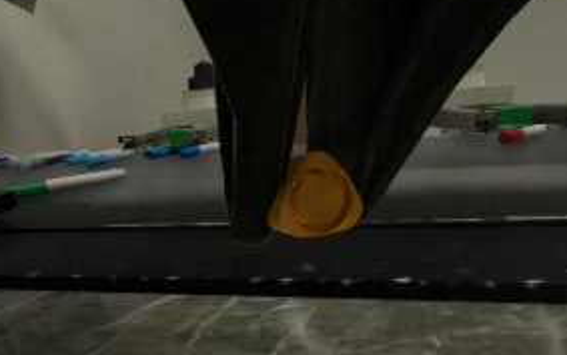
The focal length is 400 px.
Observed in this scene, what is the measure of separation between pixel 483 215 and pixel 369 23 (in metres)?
0.17

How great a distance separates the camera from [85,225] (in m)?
0.20

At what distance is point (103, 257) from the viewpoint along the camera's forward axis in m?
0.16

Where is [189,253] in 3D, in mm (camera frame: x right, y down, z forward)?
(-44, 35, 165)

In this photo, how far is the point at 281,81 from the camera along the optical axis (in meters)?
0.05

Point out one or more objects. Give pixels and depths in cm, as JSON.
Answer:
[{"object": "yellow pen cap", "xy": [297, 213], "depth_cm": 5.8}]

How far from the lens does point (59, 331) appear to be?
0.11m

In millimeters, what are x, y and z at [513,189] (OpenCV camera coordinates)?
(127, 13, 266)

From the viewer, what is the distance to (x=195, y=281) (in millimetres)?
139

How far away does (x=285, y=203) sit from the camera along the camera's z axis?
5.7 centimetres

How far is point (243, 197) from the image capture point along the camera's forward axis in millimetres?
58

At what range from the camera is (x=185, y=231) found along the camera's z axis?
0.20m
